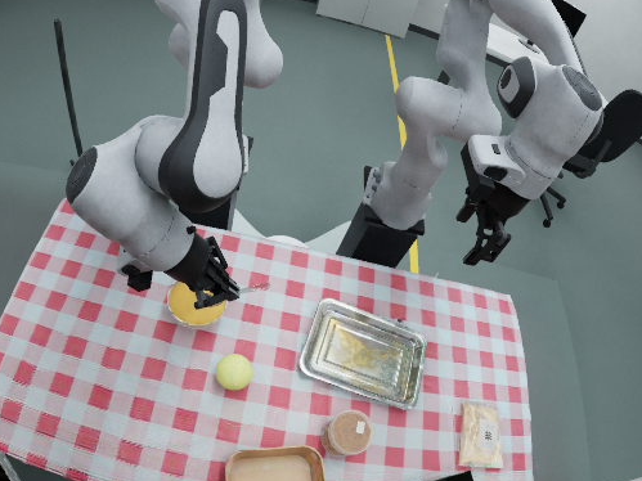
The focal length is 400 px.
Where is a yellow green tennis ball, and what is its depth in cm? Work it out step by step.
Location: (236, 364)
Endpoints: (216, 371), (252, 371)
Apparent span = 252 − 216 = 36 px
Physical span ≈ 6.3 cm
Distance from the camera = focal length × physical span / apparent span = 400 × 6.3 / 36 = 70.0 cm
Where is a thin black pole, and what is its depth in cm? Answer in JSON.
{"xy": [63, 73], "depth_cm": 106.6}
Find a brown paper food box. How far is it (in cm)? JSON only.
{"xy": [293, 471], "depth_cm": 64.8}
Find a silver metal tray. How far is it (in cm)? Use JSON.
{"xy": [366, 341], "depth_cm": 82.0}
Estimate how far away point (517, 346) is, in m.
0.870
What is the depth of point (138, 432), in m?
0.648
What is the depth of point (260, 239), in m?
0.927
